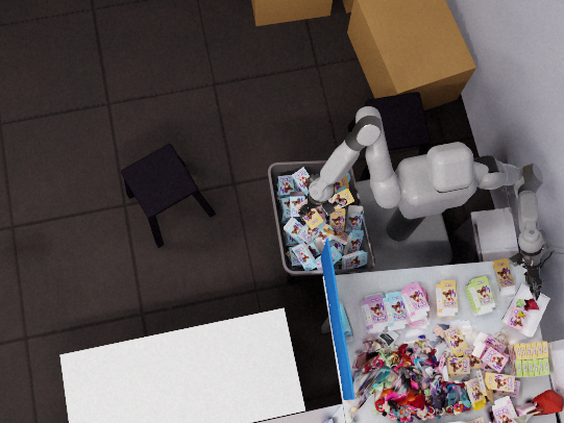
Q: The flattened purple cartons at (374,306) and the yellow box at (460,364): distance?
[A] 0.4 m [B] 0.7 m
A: A
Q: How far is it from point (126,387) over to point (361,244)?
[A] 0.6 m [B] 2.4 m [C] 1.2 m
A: C
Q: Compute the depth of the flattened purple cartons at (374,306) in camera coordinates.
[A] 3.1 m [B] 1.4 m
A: A
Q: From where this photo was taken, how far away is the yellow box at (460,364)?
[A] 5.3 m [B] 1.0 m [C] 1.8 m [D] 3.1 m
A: D
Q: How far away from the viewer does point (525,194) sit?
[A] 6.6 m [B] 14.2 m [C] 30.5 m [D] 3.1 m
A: D
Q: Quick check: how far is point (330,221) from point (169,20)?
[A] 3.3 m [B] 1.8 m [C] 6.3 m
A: B
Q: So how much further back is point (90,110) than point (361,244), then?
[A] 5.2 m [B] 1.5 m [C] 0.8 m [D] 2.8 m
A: C
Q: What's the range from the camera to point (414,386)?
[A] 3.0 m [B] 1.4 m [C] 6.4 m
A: A
